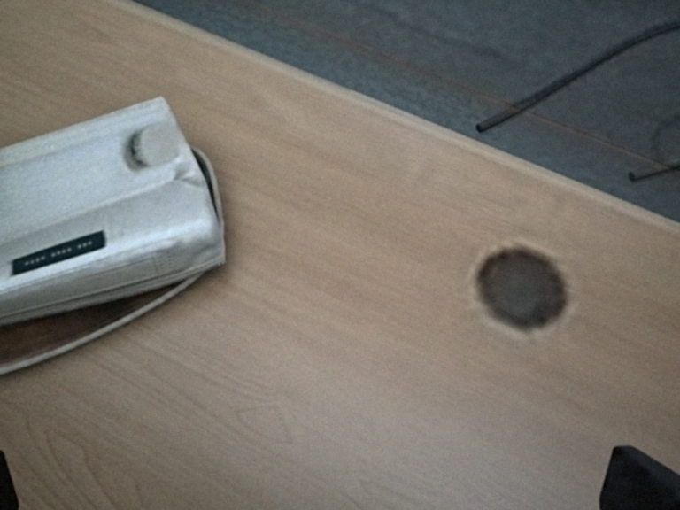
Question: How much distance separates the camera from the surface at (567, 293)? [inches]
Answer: 13.9 inches

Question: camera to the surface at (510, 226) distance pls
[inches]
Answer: 14.7 inches

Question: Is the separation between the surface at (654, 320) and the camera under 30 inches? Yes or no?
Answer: Yes

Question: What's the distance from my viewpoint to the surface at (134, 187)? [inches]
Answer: 13.4 inches

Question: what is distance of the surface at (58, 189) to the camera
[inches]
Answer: 13.1 inches

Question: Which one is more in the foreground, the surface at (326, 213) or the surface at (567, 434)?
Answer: The surface at (567, 434)

